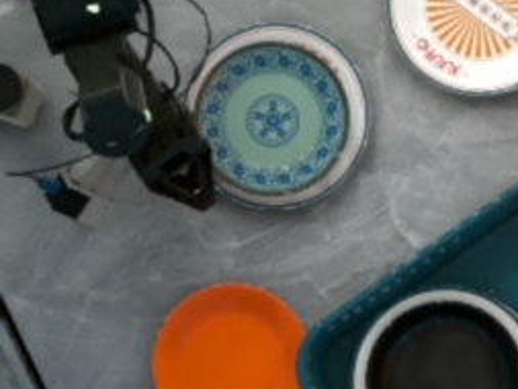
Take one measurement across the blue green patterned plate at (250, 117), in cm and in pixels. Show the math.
Actual size ≈ 14.6 cm
Edges: (248, 45), (300, 191)
Size in the image = √((300 - 248)² + (191 - 45)²) = 155 px
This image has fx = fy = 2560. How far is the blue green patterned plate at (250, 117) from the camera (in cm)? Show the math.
Depth = focal length × actual size / size in the image = 2560 × 14.6 / 155 = 241.1 cm
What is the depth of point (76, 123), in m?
2.433
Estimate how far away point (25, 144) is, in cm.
243.1
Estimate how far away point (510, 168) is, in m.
2.439
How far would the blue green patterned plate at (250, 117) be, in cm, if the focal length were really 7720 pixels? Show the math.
Depth = focal length × actual size / size in the image = 7720 × 14.6 / 155 = 727.2 cm
